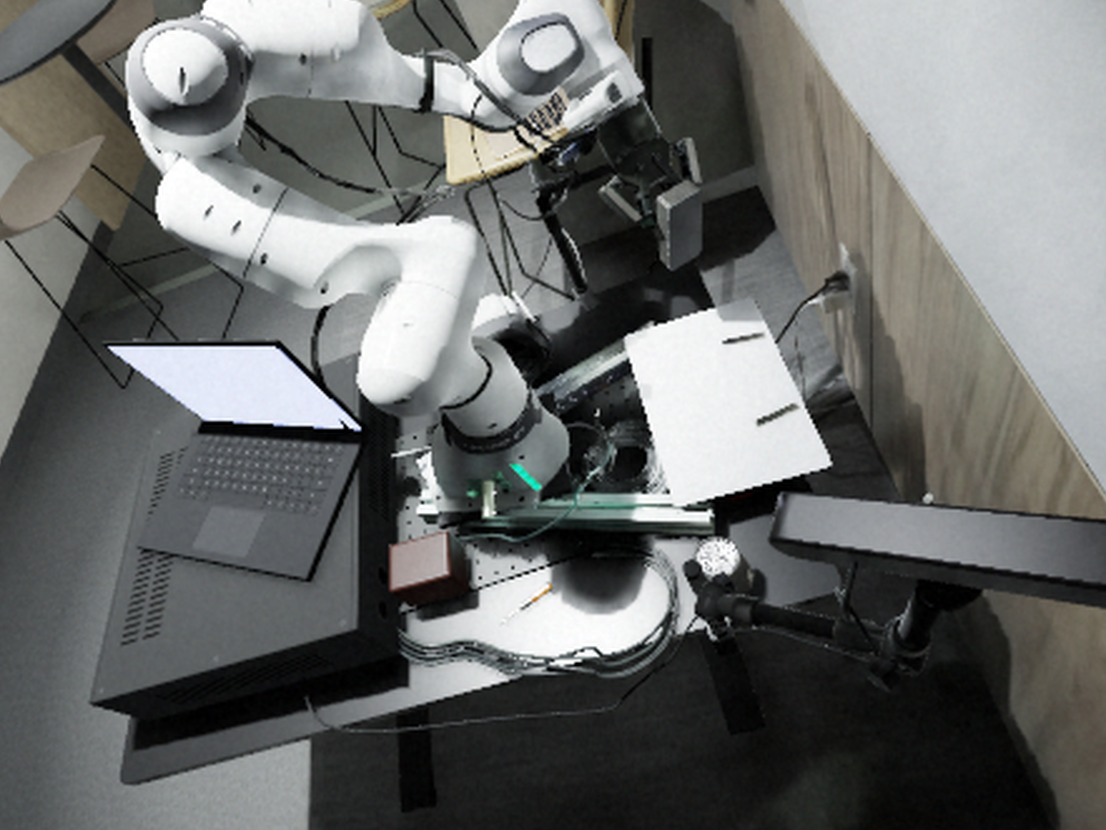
The distance between the lens and the box at (422, 560) is 103 cm.
